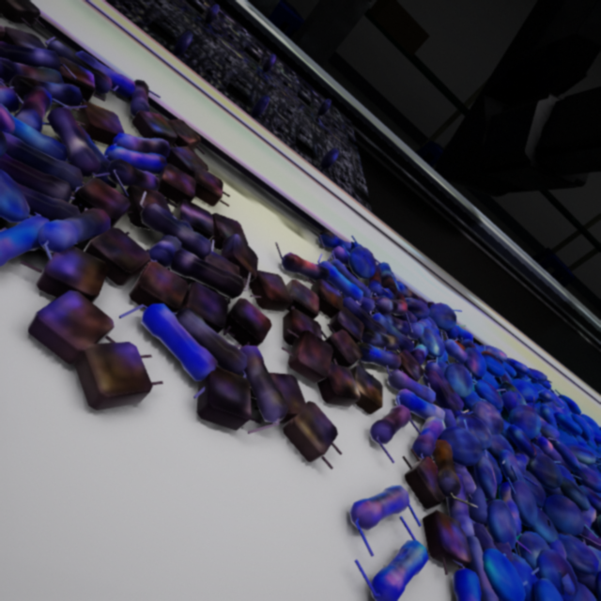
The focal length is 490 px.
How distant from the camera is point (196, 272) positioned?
0.108 meters

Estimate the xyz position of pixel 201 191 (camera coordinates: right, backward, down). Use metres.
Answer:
(-0.028, -0.136, -0.031)

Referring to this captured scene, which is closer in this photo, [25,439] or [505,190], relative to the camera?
[25,439]

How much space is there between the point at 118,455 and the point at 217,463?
18mm

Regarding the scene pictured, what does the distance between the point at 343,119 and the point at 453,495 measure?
318 mm

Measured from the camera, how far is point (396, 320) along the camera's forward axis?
0.536 ft

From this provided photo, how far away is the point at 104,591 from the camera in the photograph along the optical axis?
0.061 meters

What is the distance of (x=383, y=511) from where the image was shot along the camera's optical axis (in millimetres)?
98

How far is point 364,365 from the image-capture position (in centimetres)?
14.1

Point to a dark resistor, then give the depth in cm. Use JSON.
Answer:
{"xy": [296, 262], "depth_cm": 14.2}

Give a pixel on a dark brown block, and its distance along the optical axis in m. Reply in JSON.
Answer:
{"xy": [166, 291], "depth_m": 0.098}

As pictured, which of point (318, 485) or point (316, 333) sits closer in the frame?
point (318, 485)

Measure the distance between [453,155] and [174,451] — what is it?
0.680m

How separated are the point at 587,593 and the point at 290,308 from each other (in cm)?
10.6

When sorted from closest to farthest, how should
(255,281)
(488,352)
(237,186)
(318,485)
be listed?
(318,485), (255,281), (237,186), (488,352)

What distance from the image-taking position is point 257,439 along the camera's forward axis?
95 mm

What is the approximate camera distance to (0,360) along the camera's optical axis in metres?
0.071

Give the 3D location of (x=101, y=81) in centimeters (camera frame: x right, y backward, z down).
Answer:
(-5.5, -13.5, -6.1)

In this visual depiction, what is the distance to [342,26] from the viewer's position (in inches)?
25.33
